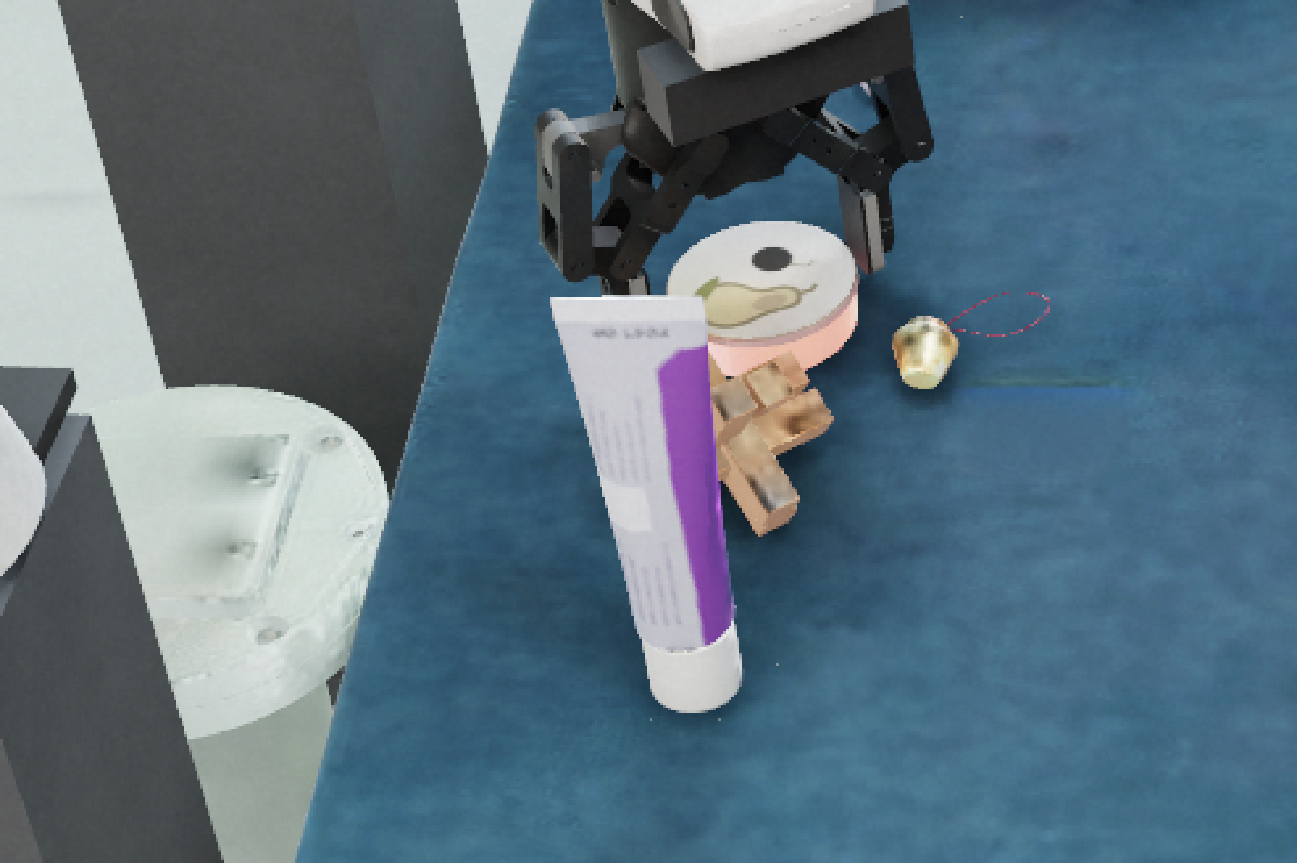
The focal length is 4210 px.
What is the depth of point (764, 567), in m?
1.486
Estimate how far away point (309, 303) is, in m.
2.022
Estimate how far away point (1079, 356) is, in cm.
155.4
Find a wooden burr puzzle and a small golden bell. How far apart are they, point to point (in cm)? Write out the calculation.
Wooden burr puzzle: pixel (761, 414), depth: about 148.6 cm
Small golden bell: pixel (932, 351), depth: about 153.7 cm
Offset in the image plane: about 6.6 cm
Depth offset = 153.7 - 148.6 = 5.1 cm
Straight-line distance = sqrt(offset in the image plane^2 + depth offset^2) = sqrt(6.6^2 + 5.1^2) = 8.3 cm
